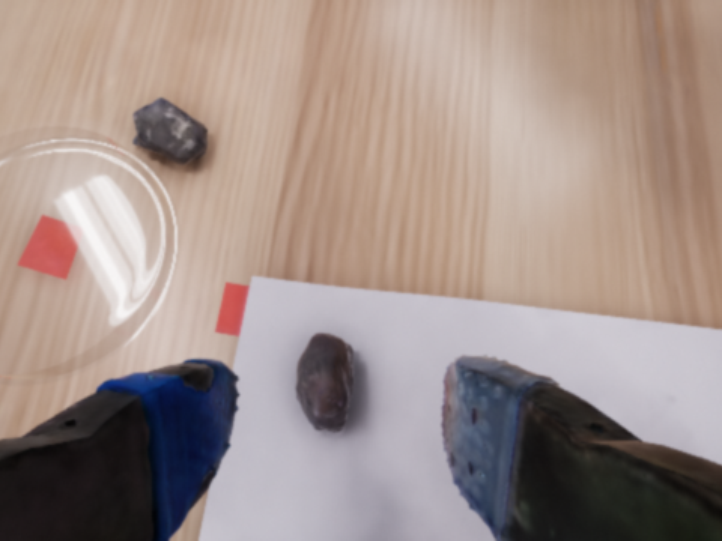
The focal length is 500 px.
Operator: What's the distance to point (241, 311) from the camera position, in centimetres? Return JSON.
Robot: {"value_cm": 18.0}
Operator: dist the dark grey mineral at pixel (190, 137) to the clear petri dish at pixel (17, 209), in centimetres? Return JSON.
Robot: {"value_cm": 7.2}
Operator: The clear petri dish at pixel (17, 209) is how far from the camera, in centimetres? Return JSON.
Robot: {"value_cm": 18.8}
